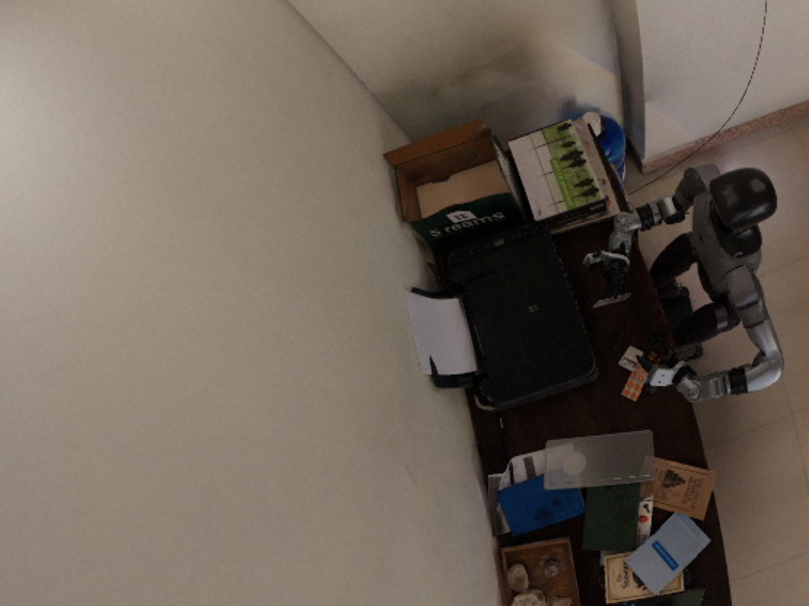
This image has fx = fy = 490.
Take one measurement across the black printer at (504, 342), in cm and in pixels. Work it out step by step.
Actual size ≈ 45.6 cm
Endpoints: (472, 243), (525, 403)
Apparent size = √((525 - 472)² + (403 - 243)²) = 169 px
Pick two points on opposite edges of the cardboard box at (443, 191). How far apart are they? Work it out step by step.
Actual size ≈ 35.5 cm
Endpoints: (400, 207), (511, 168)
Apparent size = √((511 - 400)² + (207 - 168)²) = 118 px
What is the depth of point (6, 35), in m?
0.376
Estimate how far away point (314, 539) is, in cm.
59.9
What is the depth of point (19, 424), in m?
0.315
